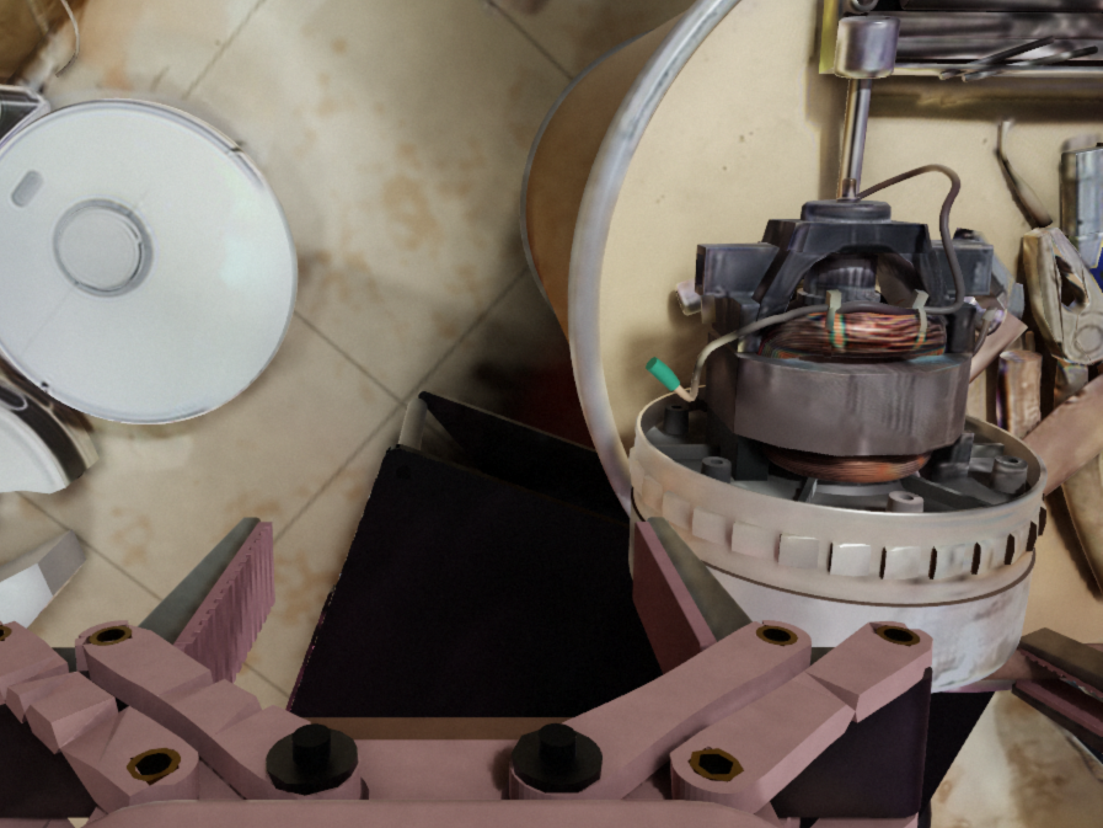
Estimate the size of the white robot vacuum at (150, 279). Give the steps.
Actual span ≈ 34.7 cm
Endpoints: (10, 139), (253, 382)
Span in the image = √((253 − 10)² + (382 − 139)²) = 344 px
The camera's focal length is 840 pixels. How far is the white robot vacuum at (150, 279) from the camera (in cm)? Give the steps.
Distance = focal length × actual span / span in the image = 840 × 34.7 / 344 = 84.7 cm
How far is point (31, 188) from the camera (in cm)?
87.0
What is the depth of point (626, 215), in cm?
37.9
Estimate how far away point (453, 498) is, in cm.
69.0
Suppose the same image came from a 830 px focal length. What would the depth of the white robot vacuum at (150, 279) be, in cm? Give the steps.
Distance = focal length × actual span / span in the image = 830 × 34.7 / 344 = 83.7 cm
